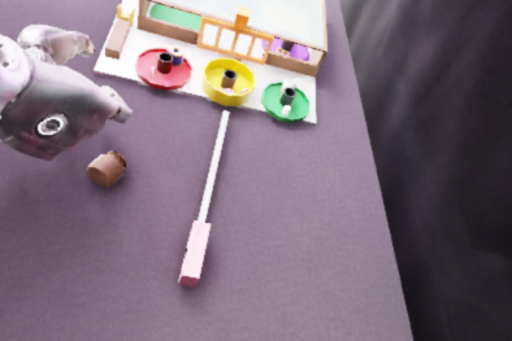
For a 6 in opening, is the yellow dish at (x=215, y=74) narrow enough? Answer yes or no.
yes
Before I do anything, I need to know how wide the green dish at (x=278, y=105) is. Report lengths in inches.
3.0 in
